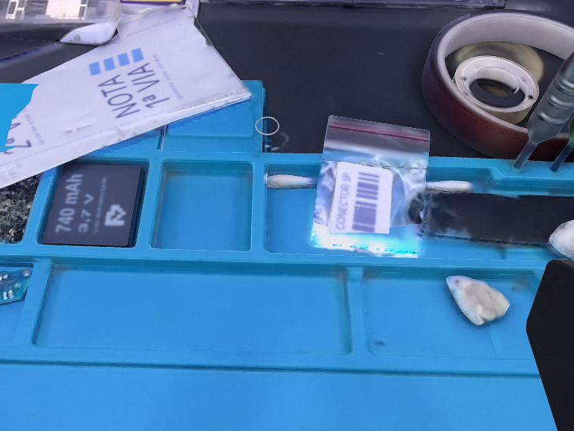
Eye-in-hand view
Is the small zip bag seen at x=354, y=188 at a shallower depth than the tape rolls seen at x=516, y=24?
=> yes
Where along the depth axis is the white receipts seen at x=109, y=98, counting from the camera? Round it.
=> 24cm
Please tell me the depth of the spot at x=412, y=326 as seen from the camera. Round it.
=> 19cm
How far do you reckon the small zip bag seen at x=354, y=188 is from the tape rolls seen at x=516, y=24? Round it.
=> 14cm
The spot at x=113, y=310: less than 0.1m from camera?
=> no
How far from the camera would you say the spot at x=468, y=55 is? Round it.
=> 28cm
